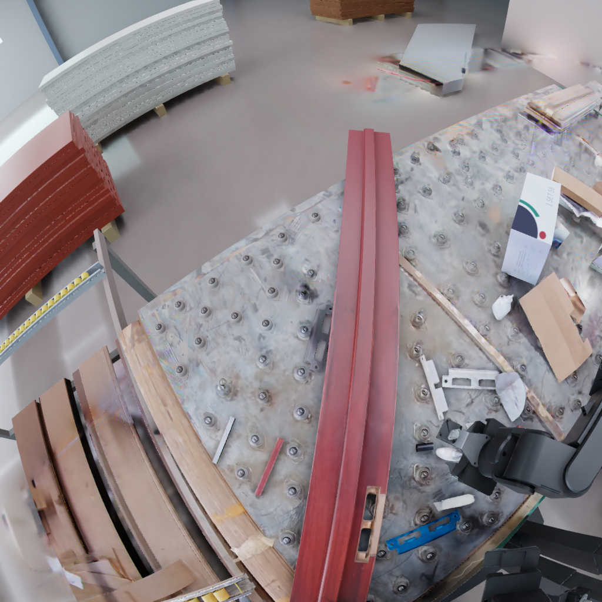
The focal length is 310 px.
**Question:** How far into the scene is the long red frame board at (x=370, y=232), counting from the camera? Reply in plain English.
**Answer:** Roughly 66.6 centimetres.

**Question:** How far into the scene is the white wrapped blade at (x=440, y=505), counting from the camera? Reply in plain English.
**Answer:** Roughly 44.4 centimetres.

**Question:** How far into the scene is the white printed carton at (x=534, y=248), counting from the camera? Reply in plain English.
**Answer:** Roughly 51.6 centimetres.

**Question:** How far into the scene is point (x=87, y=573), counting from the camera? Reply in plain English.
**Answer:** Roughly 78.5 centimetres.

**Question:** How far into the scene is the dark strike plate at (x=313, y=341), counting from the camera? Reply in plain English.
**Answer:** Roughly 61.5 centimetres.

**Question:** How far into the scene is point (x=551, y=428), counting from the camera? Reply in plain English.
**Answer:** Roughly 45.8 centimetres.

**Question:** the depth at point (x=224, y=471)? Reply in plain English.
**Answer:** Roughly 51.9 centimetres from the viewpoint.

